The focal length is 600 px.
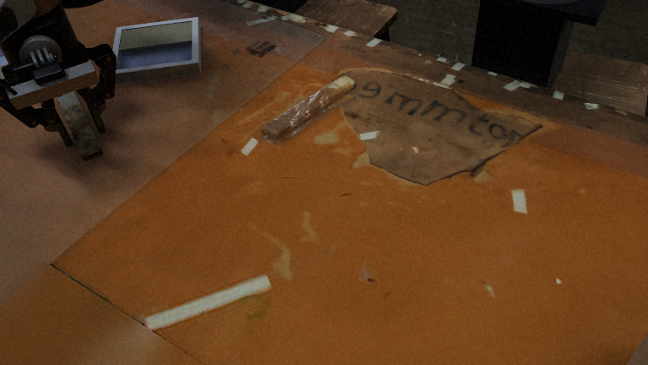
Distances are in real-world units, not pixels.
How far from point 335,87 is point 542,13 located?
0.357 m

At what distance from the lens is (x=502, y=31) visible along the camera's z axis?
0.996 meters

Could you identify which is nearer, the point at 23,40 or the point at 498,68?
the point at 23,40

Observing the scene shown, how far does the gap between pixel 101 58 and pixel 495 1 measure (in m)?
0.583

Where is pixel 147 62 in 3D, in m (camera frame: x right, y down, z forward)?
(-0.248, -0.168, 0.836)

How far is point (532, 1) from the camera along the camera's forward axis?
0.888 m

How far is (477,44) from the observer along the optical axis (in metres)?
1.036

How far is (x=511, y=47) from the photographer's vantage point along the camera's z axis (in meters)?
1.007

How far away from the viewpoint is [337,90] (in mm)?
761

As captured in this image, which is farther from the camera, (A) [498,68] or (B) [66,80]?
(A) [498,68]

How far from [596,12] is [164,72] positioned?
620 mm

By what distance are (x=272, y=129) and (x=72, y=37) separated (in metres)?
0.240

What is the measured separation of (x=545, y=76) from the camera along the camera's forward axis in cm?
100.8

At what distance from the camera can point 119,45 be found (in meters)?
0.847

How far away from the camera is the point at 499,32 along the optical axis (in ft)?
3.280

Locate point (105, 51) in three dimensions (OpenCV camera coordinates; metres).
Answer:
(-0.249, -0.148, 0.679)

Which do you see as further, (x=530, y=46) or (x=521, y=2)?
(x=530, y=46)
